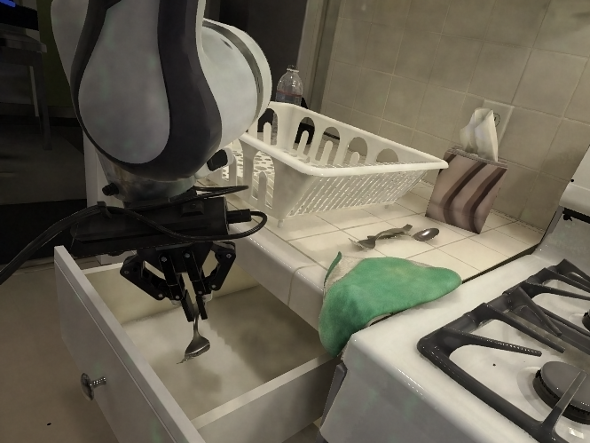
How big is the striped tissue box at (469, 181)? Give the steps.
Physical span ≈ 13.3 cm
Opposite edges: (454, 226), (478, 156)
Span in pixels = √((478 − 454)² + (226 − 156)²) = 74 px
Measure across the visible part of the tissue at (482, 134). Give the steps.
Physical span ≈ 6.7 cm
Opposite edges: (459, 134), (496, 134)
Span in pixels = 496 − 459 = 37 px
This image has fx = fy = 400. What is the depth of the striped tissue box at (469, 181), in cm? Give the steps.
Distance = focal length × physical span / span in pixels = 400 × 13.3 / 74 = 71.9 cm
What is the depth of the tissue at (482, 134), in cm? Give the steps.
Distance = focal length × physical span / span in pixels = 400 × 6.7 / 37 = 72.4 cm
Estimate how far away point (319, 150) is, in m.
1.113
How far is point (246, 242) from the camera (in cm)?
54.8
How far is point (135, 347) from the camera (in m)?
0.400
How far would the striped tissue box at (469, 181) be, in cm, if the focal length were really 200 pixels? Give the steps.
Distance = focal length × physical span / span in pixels = 200 × 13.3 / 74 = 35.9 cm
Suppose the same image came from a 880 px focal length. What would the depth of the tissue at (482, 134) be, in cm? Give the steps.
Distance = focal length × physical span / span in pixels = 880 × 6.7 / 37 = 159.4 cm
